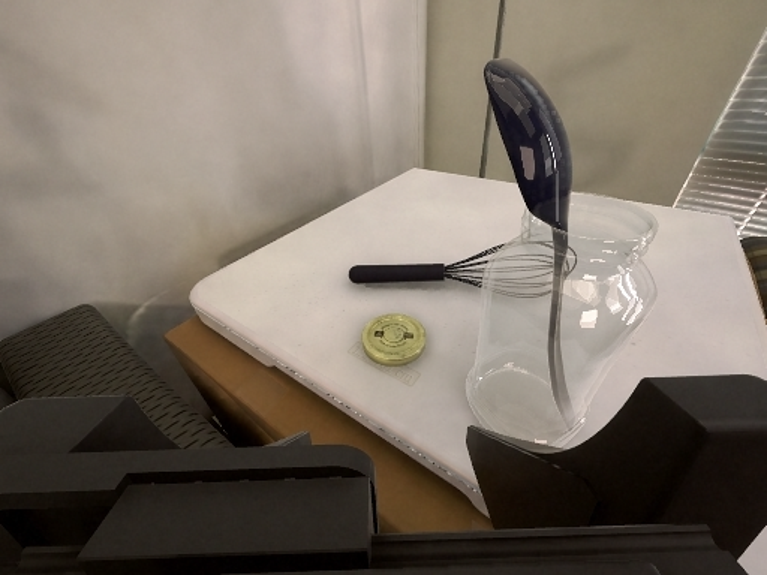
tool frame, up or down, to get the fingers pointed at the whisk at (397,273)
down

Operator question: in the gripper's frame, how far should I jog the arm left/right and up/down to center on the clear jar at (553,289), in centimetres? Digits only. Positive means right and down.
[8.2, -6.1]

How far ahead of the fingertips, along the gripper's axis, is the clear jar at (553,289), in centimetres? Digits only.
3.3

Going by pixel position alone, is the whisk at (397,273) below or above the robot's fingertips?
above

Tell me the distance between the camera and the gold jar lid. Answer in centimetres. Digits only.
30.9

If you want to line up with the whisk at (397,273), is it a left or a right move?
right

